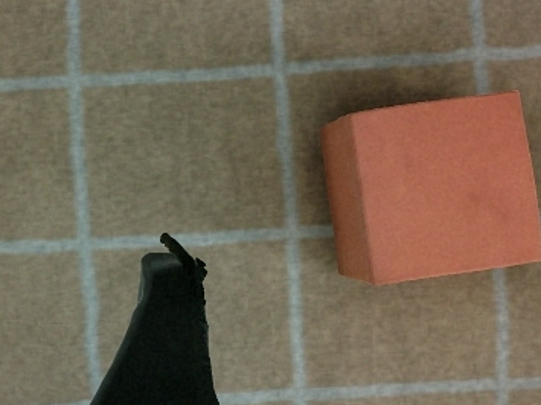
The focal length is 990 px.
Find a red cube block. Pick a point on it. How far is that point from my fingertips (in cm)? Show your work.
Where the fingertips would meet: pixel (426, 301), depth ≈ 12.5 cm
Red cube block: pixel (416, 172), depth ≈ 20.0 cm
Ahead = object depth - fingertip depth = 20.0 - 12.5 = 7.5 cm
Right of the fingertips ≈ 2.0 cm
Down from the fingertips ≈ -2.2 cm
Straight-line distance = √(ahead² + right² + down²) = √(7.5² + 2.0² + (-2.2)²) = 8.1 cm
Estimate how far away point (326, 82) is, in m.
0.234
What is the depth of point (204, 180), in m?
0.233
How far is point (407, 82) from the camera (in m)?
0.234
